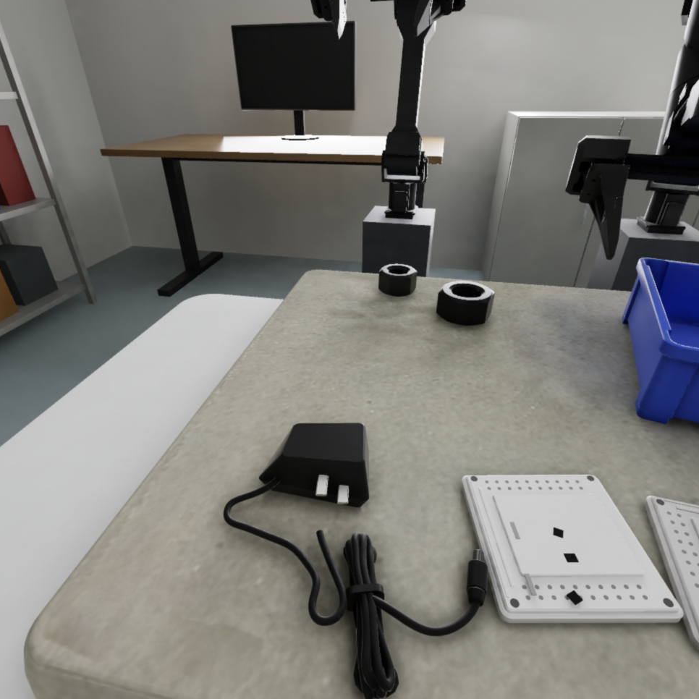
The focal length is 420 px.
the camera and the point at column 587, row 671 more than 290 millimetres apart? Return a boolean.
False
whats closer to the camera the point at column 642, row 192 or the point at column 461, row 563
The point at column 461, row 563
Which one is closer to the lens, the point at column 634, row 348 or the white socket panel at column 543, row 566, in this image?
The white socket panel at column 543, row 566
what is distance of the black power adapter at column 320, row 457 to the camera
Approx. 246 millimetres
